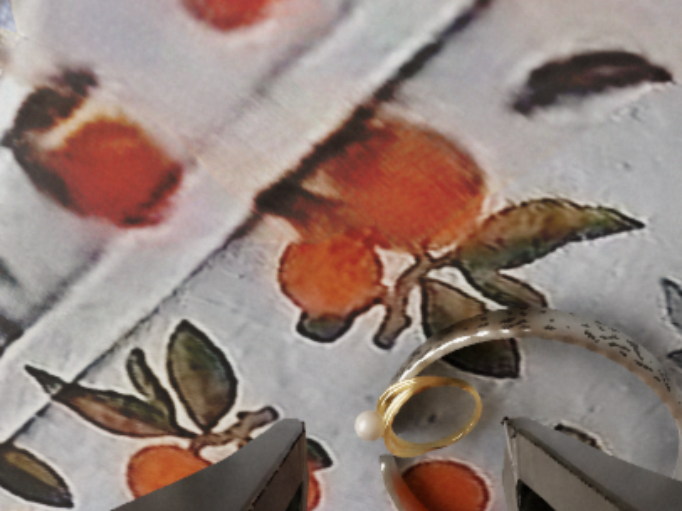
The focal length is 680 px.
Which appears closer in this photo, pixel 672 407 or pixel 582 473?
pixel 582 473

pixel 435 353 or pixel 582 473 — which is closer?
pixel 582 473

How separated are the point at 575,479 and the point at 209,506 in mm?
47

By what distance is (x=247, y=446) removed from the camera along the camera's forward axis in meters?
0.10

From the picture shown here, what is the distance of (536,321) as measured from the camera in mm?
124

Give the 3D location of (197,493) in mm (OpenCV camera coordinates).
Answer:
(-17, 28, 78)

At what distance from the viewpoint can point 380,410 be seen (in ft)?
0.45

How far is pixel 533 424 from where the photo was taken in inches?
4.58

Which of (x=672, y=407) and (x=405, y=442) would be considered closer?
(x=672, y=407)

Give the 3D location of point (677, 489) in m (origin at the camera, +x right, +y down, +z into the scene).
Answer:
(0.040, 0.028, 0.077)

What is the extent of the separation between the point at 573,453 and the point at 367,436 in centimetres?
4.7

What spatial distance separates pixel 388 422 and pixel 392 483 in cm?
2.2

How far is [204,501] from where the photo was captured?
7.5cm

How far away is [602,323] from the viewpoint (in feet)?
0.42

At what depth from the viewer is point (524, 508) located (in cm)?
11.4

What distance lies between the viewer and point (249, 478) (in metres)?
0.08

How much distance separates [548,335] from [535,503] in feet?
0.10
